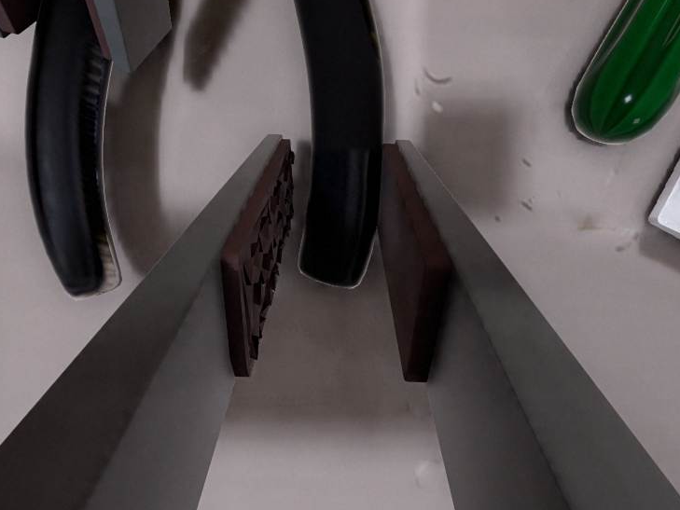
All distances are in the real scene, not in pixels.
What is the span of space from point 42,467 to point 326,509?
4.80 inches

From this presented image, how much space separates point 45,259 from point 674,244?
18.3 cm

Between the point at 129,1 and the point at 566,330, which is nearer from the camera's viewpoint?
the point at 129,1

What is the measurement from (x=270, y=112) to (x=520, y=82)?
2.79 inches

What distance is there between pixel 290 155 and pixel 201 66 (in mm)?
46

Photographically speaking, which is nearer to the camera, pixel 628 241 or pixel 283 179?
pixel 283 179

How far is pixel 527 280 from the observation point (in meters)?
0.118

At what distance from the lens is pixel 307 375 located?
119mm

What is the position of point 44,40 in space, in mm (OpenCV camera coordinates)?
(-62, -45, 83)

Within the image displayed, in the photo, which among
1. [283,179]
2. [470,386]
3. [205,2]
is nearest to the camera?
[470,386]

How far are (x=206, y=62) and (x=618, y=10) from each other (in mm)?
115

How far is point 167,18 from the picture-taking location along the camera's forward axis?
0.303 feet

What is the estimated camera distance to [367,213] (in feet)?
0.292

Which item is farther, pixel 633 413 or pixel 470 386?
pixel 633 413

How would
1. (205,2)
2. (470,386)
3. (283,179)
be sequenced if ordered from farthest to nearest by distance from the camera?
(205,2) → (283,179) → (470,386)

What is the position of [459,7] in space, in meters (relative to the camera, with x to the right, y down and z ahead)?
(0.033, -0.068, 0.110)

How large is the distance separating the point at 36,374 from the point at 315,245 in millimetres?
96

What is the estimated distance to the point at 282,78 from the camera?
0.111 m

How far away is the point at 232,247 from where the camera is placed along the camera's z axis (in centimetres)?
4.6

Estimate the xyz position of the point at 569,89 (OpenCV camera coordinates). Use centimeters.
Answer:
(6.5, -4.7, 11.3)

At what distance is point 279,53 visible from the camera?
0.361ft

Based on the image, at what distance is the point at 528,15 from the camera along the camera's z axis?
4.35 inches

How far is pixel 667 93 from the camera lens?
3.63 inches
